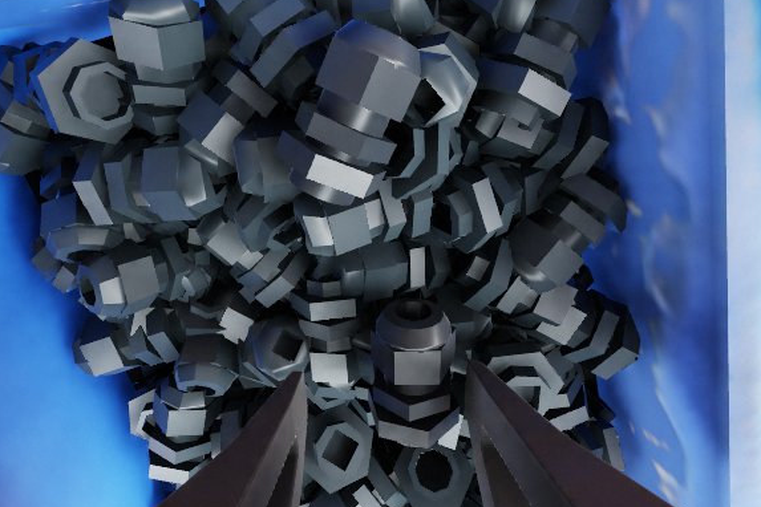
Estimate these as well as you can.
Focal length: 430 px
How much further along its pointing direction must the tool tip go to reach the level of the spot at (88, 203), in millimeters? 11 mm or so.
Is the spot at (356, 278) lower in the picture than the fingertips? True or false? False.
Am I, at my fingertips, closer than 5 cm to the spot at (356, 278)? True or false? True.
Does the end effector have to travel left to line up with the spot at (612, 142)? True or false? False.
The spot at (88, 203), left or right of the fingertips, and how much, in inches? Best guess: 2.8 in left.
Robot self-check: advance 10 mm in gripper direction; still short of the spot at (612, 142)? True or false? True.
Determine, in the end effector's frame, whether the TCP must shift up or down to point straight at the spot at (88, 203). Go up.
